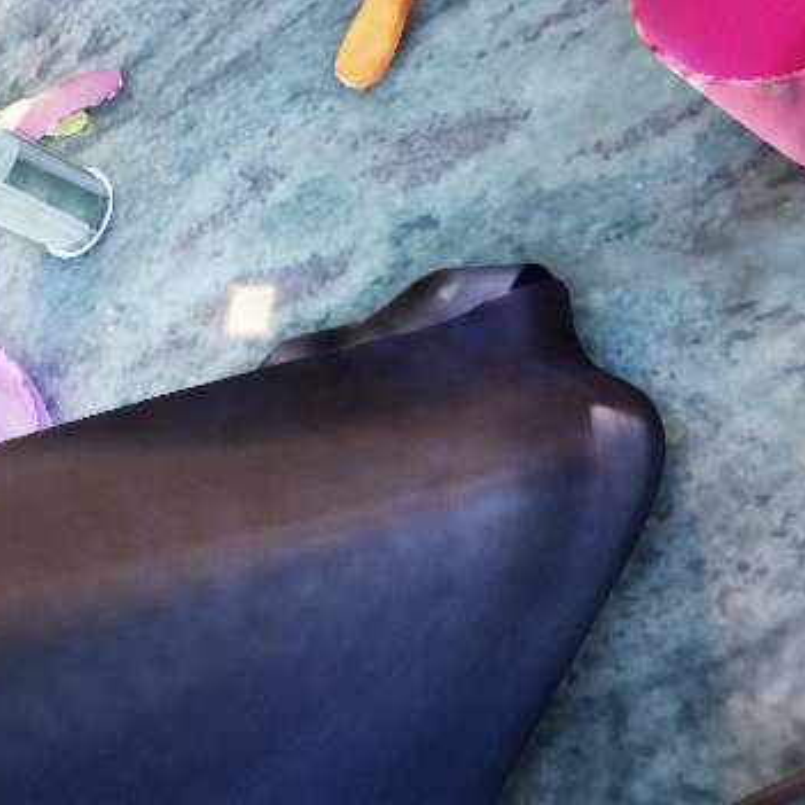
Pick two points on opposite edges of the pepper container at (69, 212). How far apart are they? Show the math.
Physical span ≈ 4.4 cm
Edge pixels: (7, 235), (46, 142)
Span in the image = sqrt((46 - 7)^2 + (235 - 142)^2) = 101 px
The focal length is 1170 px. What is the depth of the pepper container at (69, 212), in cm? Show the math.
Depth = focal length * physical span / span in the image = 1170 * 4.4 / 101 = 51.0 cm
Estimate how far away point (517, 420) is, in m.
0.271
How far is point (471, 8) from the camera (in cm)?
44.1
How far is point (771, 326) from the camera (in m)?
0.340
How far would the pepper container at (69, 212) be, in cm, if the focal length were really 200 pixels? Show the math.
Depth = focal length * physical span / span in the image = 200 * 4.4 / 101 = 8.7 cm
